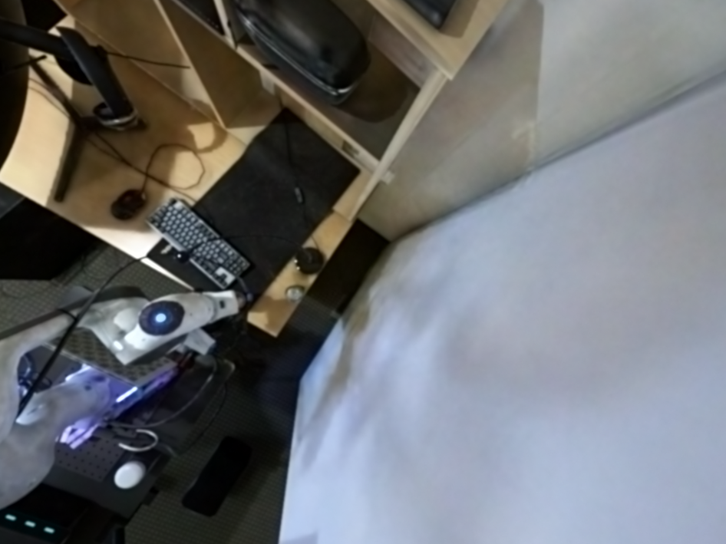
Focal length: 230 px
### Camera distance of the black desk lamp located at <311, 260>? Reply in plain English.
About 95.8 centimeters.

### From this vantage point, how far off is the black desk mat located at <237, 202>? Reply in plain English.
That's 92.4 centimeters.

### Compute the norm of the vector from the black desk lamp located at <311, 260> to the black computer mouse located at <119, 209>. Reply in plain English.
Just about 66.0 centimeters.

